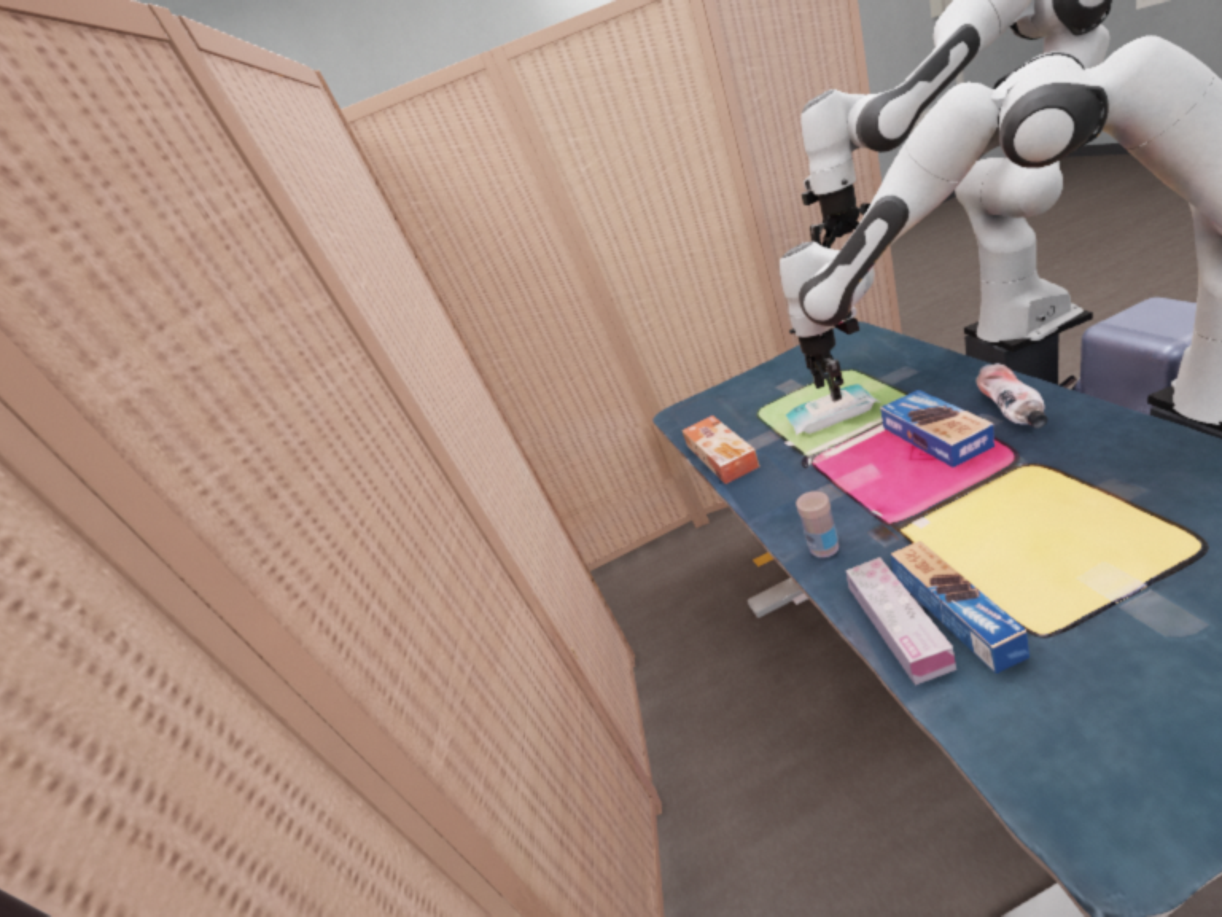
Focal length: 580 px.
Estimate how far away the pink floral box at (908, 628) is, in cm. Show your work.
Real size ≈ 19.3 cm
Opposite edges: (863, 563), (940, 675)
Size in pixels = √((940 - 863)² + (675 - 563)²) = 136 px
Depth = focal length × real size / size in pixels = 580 × 19.3 / 136 = 82.3 cm
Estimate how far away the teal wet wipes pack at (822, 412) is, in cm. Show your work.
Real size ≈ 19.0 cm
Opposite edges: (791, 425), (870, 393)
Size in pixels = √((870 - 791)² + (425 - 393)²) = 85 px
Depth = focal length × real size / size in pixels = 580 × 19.0 / 85 = 129.6 cm
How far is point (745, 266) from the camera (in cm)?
191.8
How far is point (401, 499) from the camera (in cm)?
79.1
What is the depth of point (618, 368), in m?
2.009
